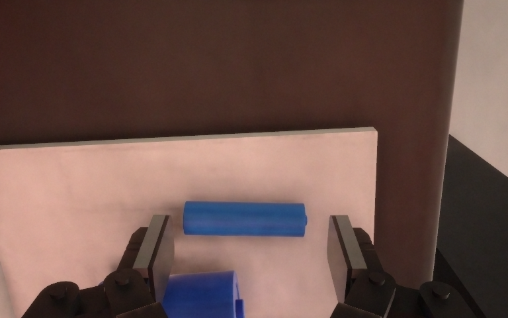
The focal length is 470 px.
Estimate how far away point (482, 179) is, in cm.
56.0
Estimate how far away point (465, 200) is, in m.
0.508
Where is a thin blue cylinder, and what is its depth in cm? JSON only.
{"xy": [260, 219], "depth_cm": 18.7}
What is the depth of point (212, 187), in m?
0.197
